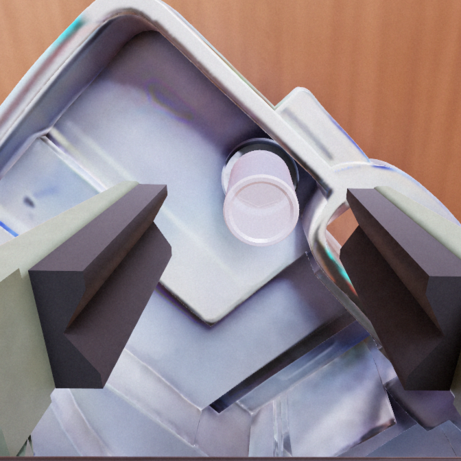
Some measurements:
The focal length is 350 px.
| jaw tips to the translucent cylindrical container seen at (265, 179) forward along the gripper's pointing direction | 0.017 metres |
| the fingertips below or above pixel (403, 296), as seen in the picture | above |
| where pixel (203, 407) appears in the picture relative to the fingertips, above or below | below |
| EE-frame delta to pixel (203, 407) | 0.040 metres left; 0.182 metres down; 0.100 metres forward |
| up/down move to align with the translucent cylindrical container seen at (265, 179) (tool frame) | 0.008 metres up |
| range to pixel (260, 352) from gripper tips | 0.166 metres |
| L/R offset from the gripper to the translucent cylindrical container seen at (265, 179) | 0.003 metres right |
